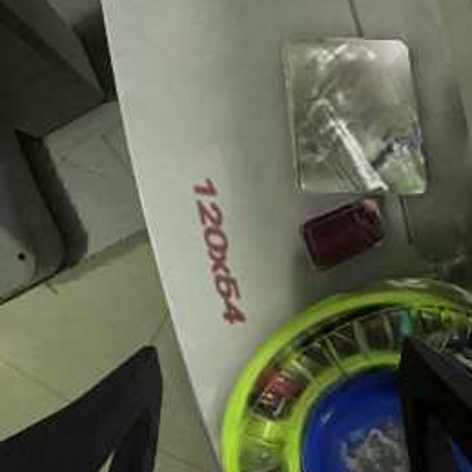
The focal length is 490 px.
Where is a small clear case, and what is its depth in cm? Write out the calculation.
Location: (341, 124)
Edge pixels: (346, 38), (362, 194)
Span in pixels = √((362 - 346)² + (194 - 38)²) = 157 px
True span ≈ 6.4 cm
Depth = focal length × true span / span in pixels = 490 × 6.4 / 157 = 20.0 cm
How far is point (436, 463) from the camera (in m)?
0.087
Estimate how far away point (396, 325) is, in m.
0.184
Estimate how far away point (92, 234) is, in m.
0.664
